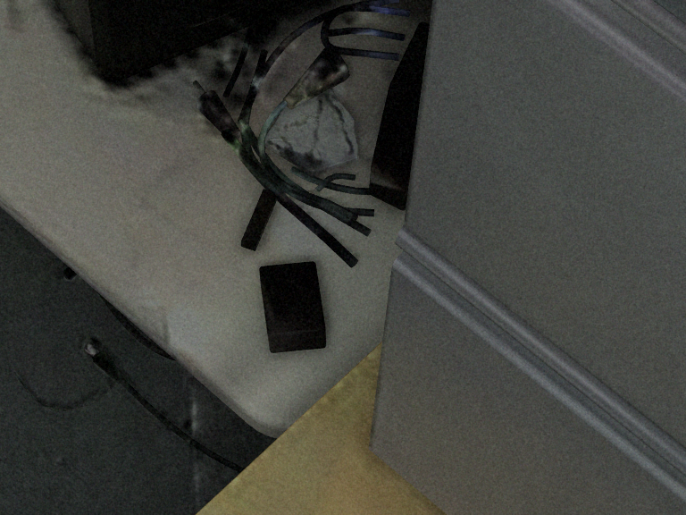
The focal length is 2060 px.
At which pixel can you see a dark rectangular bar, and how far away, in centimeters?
(246, 240), 164.8 centimeters

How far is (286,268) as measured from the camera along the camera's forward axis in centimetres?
161.1

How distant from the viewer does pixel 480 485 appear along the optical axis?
1.243 meters

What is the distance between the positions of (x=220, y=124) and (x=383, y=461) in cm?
41.2

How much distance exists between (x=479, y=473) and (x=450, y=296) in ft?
0.577

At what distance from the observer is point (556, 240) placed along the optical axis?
96.1 cm

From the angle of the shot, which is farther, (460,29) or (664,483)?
(664,483)

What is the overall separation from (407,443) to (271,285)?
0.351 m

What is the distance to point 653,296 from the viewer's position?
93.3cm

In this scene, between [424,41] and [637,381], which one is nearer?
[637,381]

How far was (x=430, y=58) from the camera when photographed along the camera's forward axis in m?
0.925

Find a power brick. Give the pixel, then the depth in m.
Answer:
(280, 282), 1.606 m

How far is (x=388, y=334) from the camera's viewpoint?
1179mm

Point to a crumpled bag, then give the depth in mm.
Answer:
(319,133), 1697 mm

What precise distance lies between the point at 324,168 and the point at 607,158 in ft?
2.684

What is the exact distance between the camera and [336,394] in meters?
1.410

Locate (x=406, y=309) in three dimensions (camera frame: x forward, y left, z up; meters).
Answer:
(1.134, -0.035, -0.029)

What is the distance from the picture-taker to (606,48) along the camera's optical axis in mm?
817

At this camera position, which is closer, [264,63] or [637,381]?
[637,381]

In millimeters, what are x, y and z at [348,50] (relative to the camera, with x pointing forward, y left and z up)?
(1734, -5, 174)
